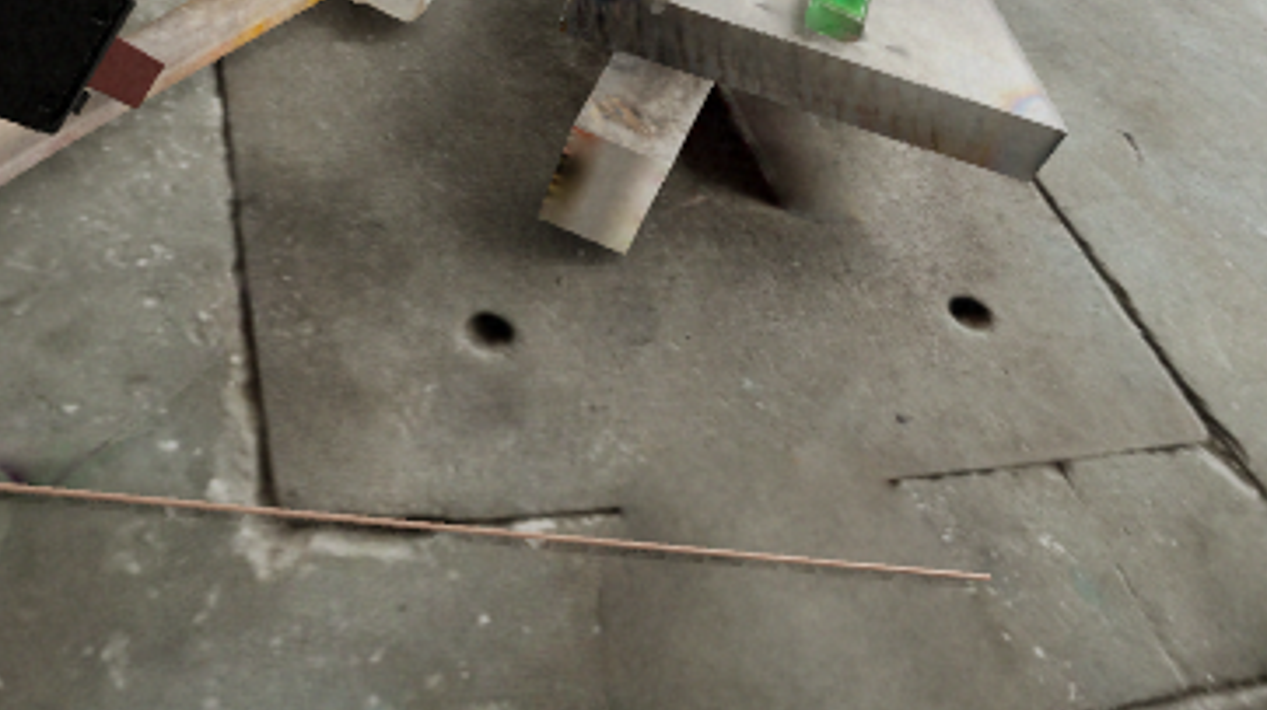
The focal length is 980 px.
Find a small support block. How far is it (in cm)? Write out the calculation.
Location: (638, 138)
Opposite edges: (576, 234), (663, 66)
Apparent size = sqrt((663 - 576)**2 + (234 - 66)**2) = 189 px
Physical size ~ 7.4 cm
Distance = focal length * physical size / apparent size = 980 * 7.4 / 189 = 38.4 cm
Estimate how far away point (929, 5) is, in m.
0.446
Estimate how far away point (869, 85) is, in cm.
38.2
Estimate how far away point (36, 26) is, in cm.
23.7
